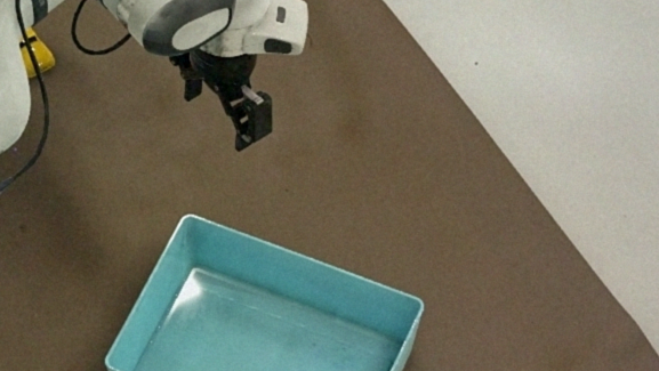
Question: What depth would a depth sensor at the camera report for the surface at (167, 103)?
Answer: 3.30 m

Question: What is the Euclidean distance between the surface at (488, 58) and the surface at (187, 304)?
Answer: 0.55 m

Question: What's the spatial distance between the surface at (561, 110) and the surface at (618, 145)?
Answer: 0.09 m

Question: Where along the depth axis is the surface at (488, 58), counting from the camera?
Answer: 3.36 m

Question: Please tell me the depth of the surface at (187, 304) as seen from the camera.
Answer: 3.13 m

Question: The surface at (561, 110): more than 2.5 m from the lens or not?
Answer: yep

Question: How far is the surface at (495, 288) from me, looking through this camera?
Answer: 3.16 m

